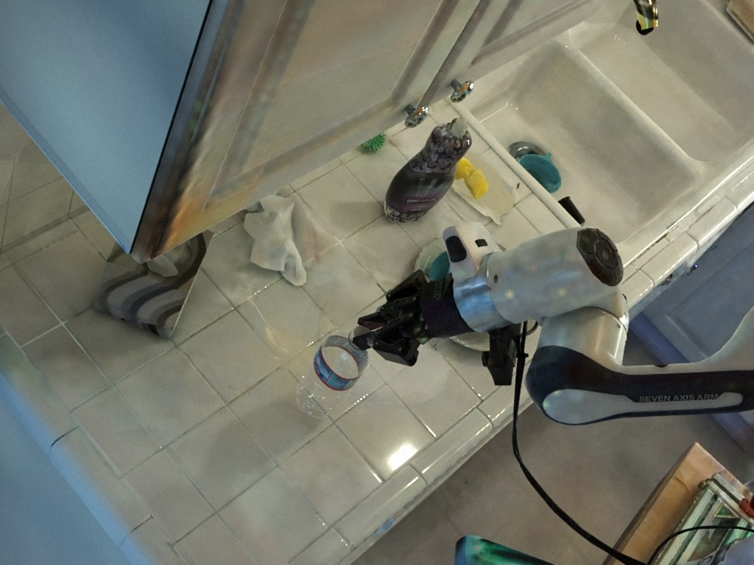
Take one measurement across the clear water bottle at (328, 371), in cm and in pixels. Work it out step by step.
Physical size ≈ 6.6 cm
Edge pixels: (311, 362), (354, 386)
Size in pixels = sqrt((354 - 311)^2 + (386 - 362)^2) = 49 px
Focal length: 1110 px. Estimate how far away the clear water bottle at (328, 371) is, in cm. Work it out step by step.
Distance = focal length * physical size / size in pixels = 1110 * 6.6 / 49 = 149.5 cm
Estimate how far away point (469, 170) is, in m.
1.902
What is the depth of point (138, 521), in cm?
141.6
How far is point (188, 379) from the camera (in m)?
1.546
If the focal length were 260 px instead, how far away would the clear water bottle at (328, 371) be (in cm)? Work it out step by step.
Distance = focal length * physical size / size in pixels = 260 * 6.6 / 49 = 35.0 cm
